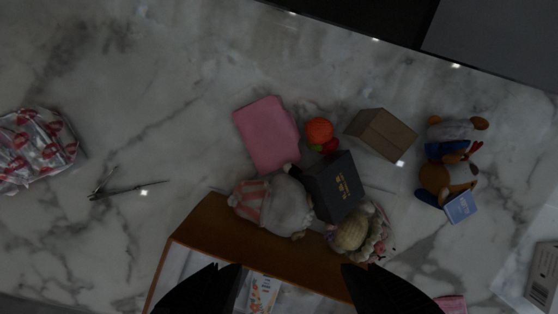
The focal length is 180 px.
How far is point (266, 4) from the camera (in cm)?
23.2
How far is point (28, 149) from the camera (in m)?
0.236
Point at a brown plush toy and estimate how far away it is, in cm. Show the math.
Pixel: (445, 172)
Endpoints: (444, 212), (457, 119)
Apparent size = sqrt((457 - 444)^2 + (212 - 119)^2) = 94 px
Physical size ≈ 12.0 cm
Depth = focal length * physical size / apparent size = 180 * 12.0 / 94 = 23.0 cm
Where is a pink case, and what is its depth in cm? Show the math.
Pixel: (259, 116)
Endpoints: (245, 145), (295, 122)
Apparent size = sqrt((295 - 245)^2 + (145 - 122)^2) = 55 px
Physical size ≈ 7.8 cm
Depth = focal length * physical size / apparent size = 180 * 7.8 / 55 = 25.5 cm
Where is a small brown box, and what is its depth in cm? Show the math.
Pixel: (382, 145)
Endpoints: (355, 115), (404, 152)
Apparent size = sqrt((404 - 355)^2 + (152 - 115)^2) = 61 px
Physical size ≈ 7.8 cm
Depth = focal length * physical size / apparent size = 180 * 7.8 / 61 = 23.0 cm
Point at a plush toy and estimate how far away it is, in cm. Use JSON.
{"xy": [379, 240], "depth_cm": 21.6}
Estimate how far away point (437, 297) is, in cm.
33.1
